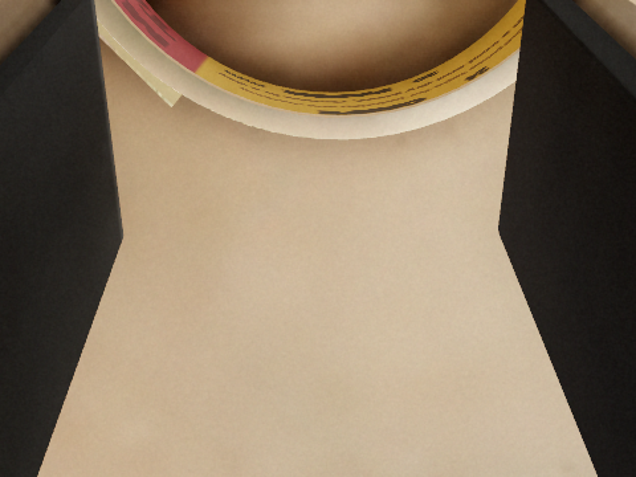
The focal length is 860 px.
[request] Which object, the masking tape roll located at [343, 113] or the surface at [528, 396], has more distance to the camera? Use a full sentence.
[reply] Of the masking tape roll located at [343, 113] and the surface at [528, 396], the camera is farther from the surface at [528, 396].
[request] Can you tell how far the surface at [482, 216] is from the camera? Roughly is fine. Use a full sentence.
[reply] The surface at [482, 216] has a depth from the camera of 0.16 m.
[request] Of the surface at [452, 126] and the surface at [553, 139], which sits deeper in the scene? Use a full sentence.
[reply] Of the surface at [452, 126] and the surface at [553, 139], the one with the larger depth is the surface at [452, 126].
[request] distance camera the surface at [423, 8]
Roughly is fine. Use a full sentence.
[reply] In camera coordinates, the surface at [423, 8] has a depth of 0.15 m.
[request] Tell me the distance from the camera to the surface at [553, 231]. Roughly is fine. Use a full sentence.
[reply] The surface at [553, 231] lies at roughly 0.08 m from the camera.
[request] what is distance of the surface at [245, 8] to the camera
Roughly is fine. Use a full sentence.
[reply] The camera sees the surface at [245, 8] at a depth of 0.14 m.
